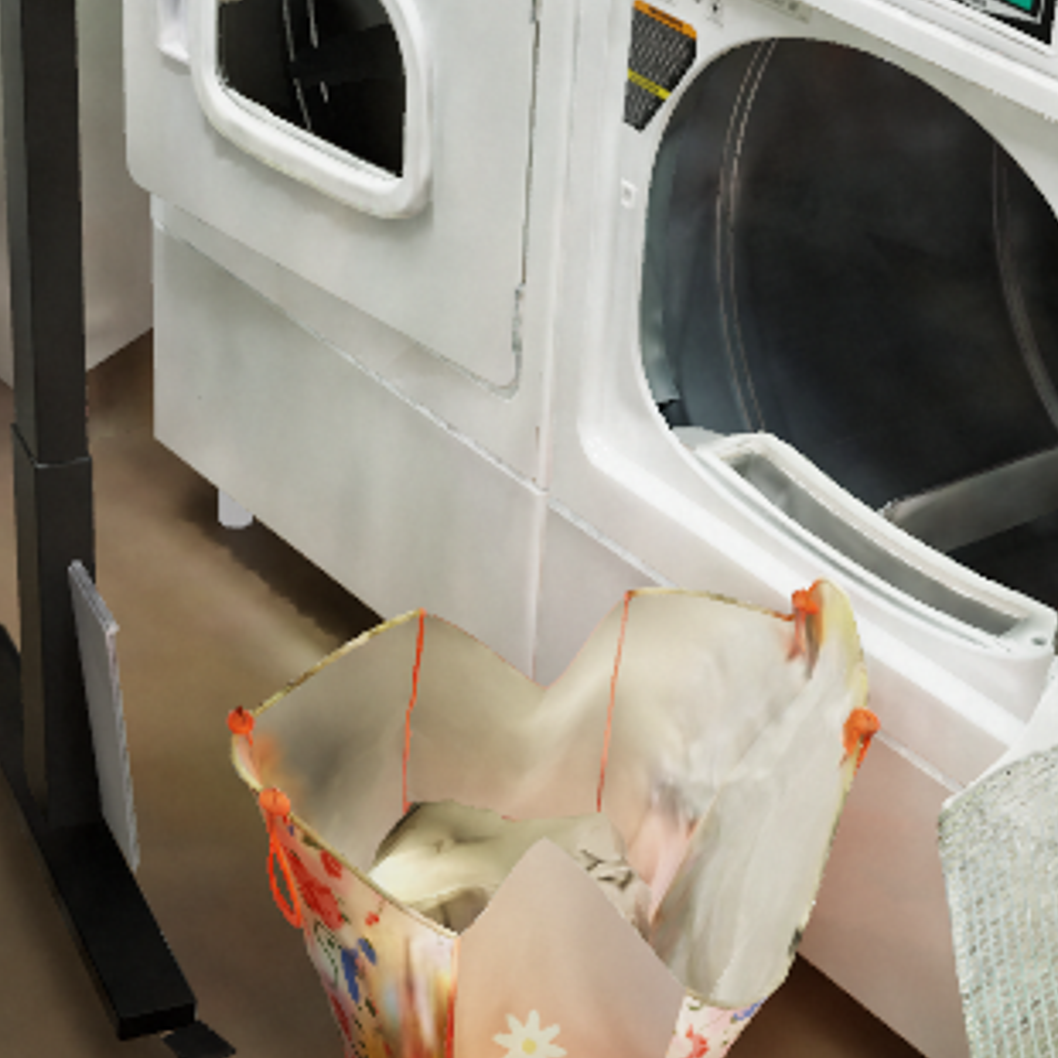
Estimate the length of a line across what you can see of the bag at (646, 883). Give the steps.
True size ≈ 42.1 cm
Endpoints: (323, 982), (838, 825)
Size in pixels = √((838 − 323)² + (982 − 825)²) = 538 px
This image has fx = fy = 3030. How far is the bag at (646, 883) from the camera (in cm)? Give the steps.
Depth = focal length × true size ÷ size in pixels = 3030 × 42.1 ÷ 538 = 237.1 cm
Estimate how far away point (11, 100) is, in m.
2.314
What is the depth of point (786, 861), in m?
2.329
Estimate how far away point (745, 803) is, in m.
2.456
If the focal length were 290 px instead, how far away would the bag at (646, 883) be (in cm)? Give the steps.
Depth = focal length × true size ÷ size in pixels = 290 × 42.1 ÷ 538 = 22.7 cm
